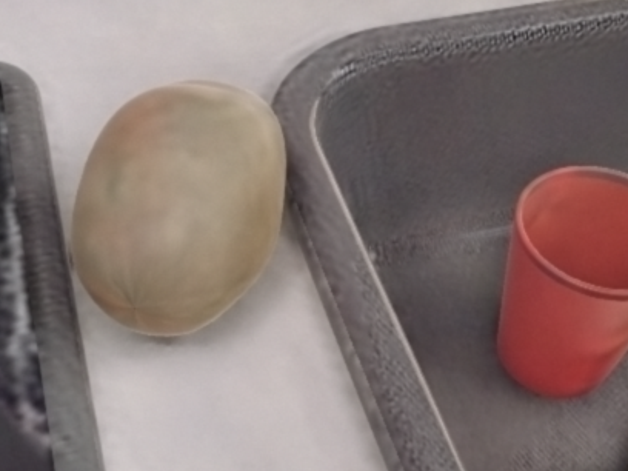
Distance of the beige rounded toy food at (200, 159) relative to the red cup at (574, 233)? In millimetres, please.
132
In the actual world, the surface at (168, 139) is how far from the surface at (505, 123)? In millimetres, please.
136
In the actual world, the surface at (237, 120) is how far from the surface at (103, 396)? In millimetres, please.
57
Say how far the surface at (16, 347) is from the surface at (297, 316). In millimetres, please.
55
